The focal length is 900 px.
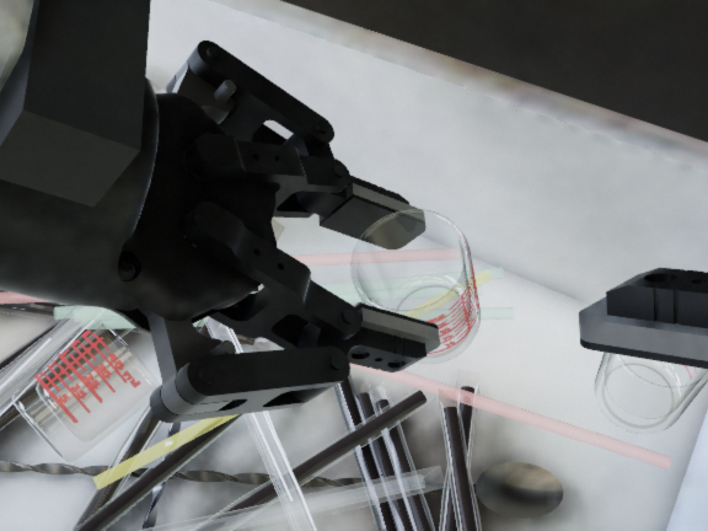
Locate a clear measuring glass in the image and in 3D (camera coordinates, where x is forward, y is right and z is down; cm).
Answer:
(90, 395), at (39.0, -11.4, 5.6)

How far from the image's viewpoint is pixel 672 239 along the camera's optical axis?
381mm

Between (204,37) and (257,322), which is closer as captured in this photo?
(257,322)

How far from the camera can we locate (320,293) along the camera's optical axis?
297mm

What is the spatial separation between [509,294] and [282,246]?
0.394 feet

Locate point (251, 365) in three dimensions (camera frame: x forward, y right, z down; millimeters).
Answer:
(267, -30, 30)

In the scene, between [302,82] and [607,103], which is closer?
[607,103]

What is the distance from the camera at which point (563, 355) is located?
43.4 cm

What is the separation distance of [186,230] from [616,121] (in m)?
0.182

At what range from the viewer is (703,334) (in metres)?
0.170

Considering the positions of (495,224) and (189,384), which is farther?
(495,224)

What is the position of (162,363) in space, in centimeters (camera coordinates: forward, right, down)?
(26.6, -5.6, 2.9)

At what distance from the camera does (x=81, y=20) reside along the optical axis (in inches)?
7.82

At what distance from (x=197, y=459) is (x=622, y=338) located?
0.273 m

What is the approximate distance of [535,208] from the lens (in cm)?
41.0

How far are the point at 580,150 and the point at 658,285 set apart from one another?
196 millimetres

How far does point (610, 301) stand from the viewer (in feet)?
0.611

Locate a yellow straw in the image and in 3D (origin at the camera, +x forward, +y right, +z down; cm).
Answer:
(130, 467), at (38.7, -9.5, 8.6)

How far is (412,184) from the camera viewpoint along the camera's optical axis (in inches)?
17.42

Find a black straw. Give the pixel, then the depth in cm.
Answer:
[337,451], 39.3 cm
